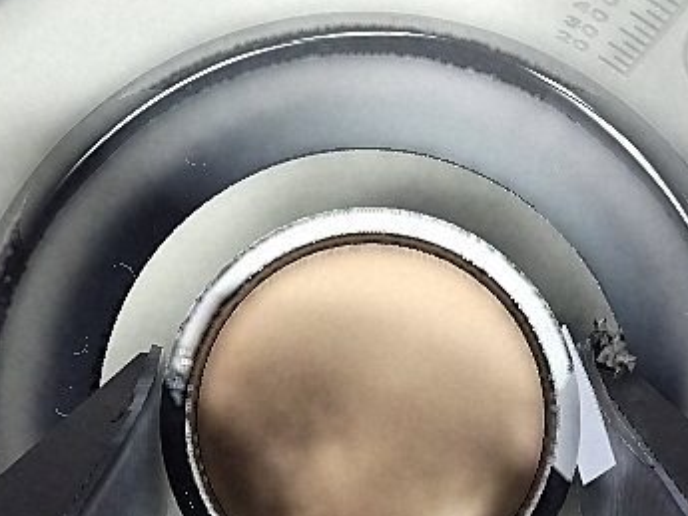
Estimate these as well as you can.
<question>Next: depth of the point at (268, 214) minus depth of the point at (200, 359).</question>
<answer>0.028 m</answer>
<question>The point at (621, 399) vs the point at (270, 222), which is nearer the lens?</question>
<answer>the point at (621, 399)</answer>
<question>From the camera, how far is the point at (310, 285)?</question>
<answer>0.107 m</answer>
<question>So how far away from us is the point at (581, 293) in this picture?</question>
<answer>0.134 m</answer>
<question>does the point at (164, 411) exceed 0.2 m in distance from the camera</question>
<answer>no</answer>
